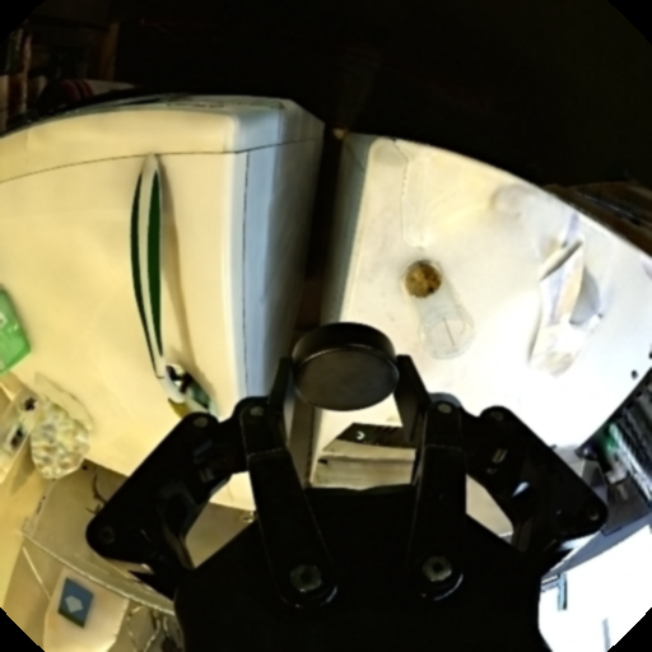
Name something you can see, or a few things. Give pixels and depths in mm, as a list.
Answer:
- scrub brush (148, 285): 180 mm
- white cloth (559, 357): 341 mm
- white appliance (191, 134): 150 mm
- clear cylindrical container (431, 296): 228 mm
- black round cap (336, 359): 121 mm

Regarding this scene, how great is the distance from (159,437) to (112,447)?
19.2cm

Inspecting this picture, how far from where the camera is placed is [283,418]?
0.101 meters

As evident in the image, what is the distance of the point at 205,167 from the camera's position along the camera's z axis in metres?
0.165

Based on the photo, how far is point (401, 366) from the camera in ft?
0.406

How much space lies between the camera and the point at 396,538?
0.177 ft

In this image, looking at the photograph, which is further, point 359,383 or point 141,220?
point 141,220

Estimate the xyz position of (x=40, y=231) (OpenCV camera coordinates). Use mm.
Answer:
(-287, -95, 187)

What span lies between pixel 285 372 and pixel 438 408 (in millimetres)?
61

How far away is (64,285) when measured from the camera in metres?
0.226

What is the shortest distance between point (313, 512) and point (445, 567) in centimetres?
3.3

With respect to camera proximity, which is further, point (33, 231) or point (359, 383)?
point (33, 231)

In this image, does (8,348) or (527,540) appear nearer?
(527,540)

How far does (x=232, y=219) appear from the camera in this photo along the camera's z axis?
0.192m

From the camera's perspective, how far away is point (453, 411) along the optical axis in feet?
0.295

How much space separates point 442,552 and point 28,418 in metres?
0.687

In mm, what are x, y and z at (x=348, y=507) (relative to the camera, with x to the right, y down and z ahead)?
(5, 44, 63)

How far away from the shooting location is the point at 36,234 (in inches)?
7.46
